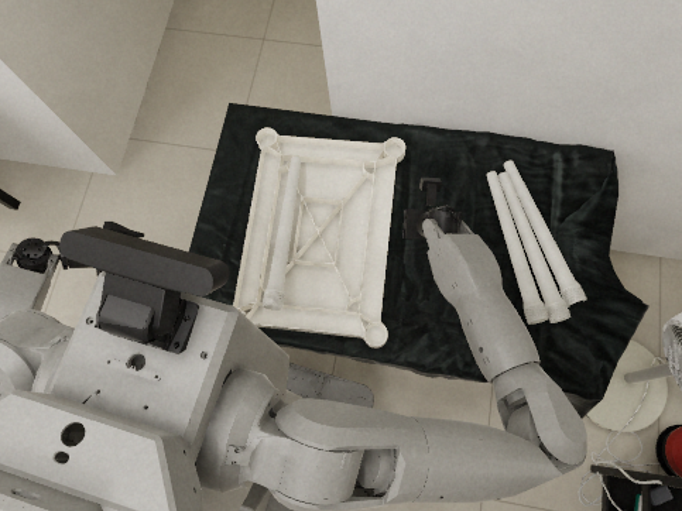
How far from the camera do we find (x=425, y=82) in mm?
1401

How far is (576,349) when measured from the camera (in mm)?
1369

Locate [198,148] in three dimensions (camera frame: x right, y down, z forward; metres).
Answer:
(-0.629, -0.470, 2.464)

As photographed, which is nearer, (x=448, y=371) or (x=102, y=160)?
(x=448, y=371)

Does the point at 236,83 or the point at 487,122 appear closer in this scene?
the point at 487,122

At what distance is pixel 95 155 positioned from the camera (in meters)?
2.279

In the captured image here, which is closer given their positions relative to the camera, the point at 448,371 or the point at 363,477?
the point at 363,477

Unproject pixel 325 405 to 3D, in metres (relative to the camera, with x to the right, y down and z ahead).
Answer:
(-0.021, 0.199, 0.737)

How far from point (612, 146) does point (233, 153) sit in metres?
1.053

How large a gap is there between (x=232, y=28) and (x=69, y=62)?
0.872 metres

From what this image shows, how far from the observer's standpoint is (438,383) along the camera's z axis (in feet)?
6.873

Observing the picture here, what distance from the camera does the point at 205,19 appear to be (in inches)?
105.46

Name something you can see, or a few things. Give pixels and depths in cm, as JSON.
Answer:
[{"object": "white table leg", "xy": [528, 239], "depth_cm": 142.9}]

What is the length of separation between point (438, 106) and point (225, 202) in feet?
2.093

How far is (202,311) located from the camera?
0.659 m

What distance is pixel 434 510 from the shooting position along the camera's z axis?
1.963 m

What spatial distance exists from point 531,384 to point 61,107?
6.122 feet

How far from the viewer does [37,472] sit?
1.757 ft
